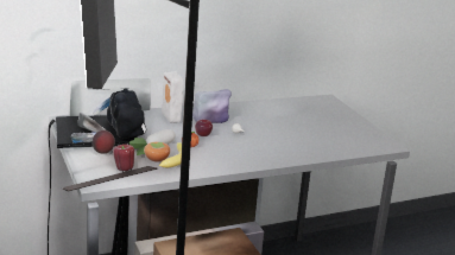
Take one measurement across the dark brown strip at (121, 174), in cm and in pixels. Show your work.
True span ~ 29.8 cm
Edges: (63, 189), (153, 167)
Span in pixels = sqrt((153 - 63)**2 + (189 - 167)**2) = 93 px
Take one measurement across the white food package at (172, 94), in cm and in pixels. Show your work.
True span ~ 19.4 cm
Edges: (171, 123), (174, 71)
Span in pixels = sqrt((174 - 171)**2 + (123 - 71)**2) = 52 px
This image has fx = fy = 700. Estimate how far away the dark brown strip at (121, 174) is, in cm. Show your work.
Depth = focal length * true span / span in pixels = 700 * 29.8 / 93 = 224.3 cm
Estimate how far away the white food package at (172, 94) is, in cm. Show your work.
Depth = focal length * true span / span in pixels = 700 * 19.4 / 52 = 261.2 cm
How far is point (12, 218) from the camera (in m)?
2.65
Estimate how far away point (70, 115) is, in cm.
256.6
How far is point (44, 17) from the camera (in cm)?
243.9
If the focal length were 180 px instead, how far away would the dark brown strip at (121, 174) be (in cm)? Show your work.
Depth = focal length * true span / span in pixels = 180 * 29.8 / 93 = 57.7 cm
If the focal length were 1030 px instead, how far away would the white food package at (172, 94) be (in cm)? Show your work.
Depth = focal length * true span / span in pixels = 1030 * 19.4 / 52 = 384.3 cm
